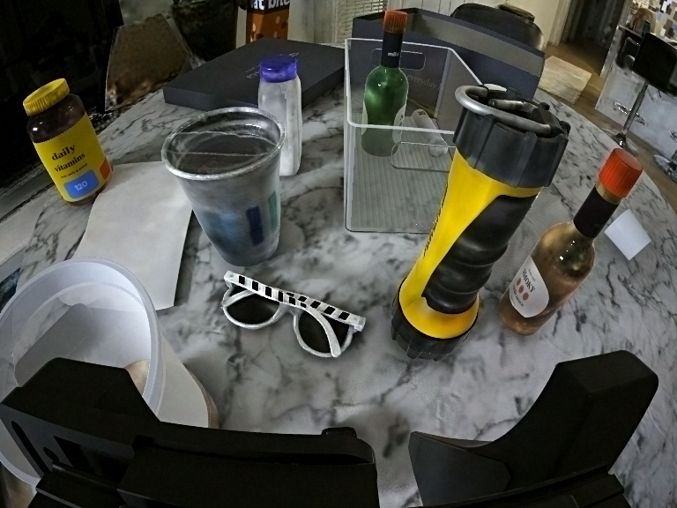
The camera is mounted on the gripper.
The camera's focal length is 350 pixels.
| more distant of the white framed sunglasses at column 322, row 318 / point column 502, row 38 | point column 502, row 38 |
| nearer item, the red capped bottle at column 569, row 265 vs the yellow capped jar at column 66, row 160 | red capped bottle |
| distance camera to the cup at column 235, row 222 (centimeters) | 26.1 |
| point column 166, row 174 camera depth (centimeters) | 40.3 |
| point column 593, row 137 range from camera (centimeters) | 54.2 |
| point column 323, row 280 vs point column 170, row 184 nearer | point column 323, row 280 |
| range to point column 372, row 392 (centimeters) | 24.9 |
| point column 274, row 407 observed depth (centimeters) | 23.9 |
